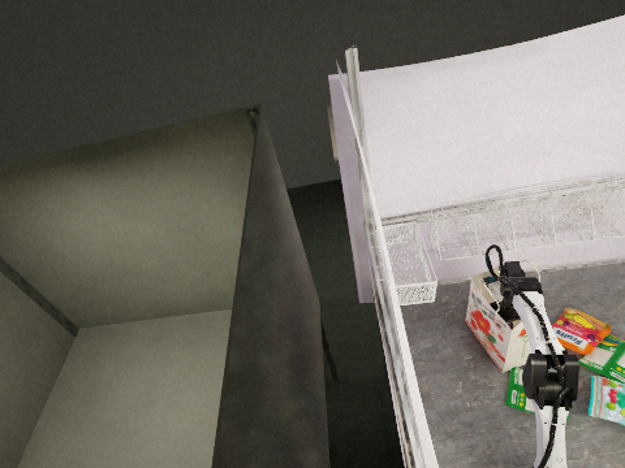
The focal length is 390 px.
Along the viewing direction, how far away is the orange snack bag near (586, 329) in centimetres? -> 136
quick q: the spot at (574, 352) farther from cam than the spot at (318, 251)? -> no
Checking: how far is the white paper bag near (495, 343) from my camera right now in centimetres? -> 128
Where along the depth axis is the spot at (559, 295), counting from the camera in centimetres? -> 150
Give the depth of the spot at (488, 458) relative to the camera. I need it in centimetres. -> 117
Can you tell how far the spot at (550, 274) is from the camera in centimetres? -> 157
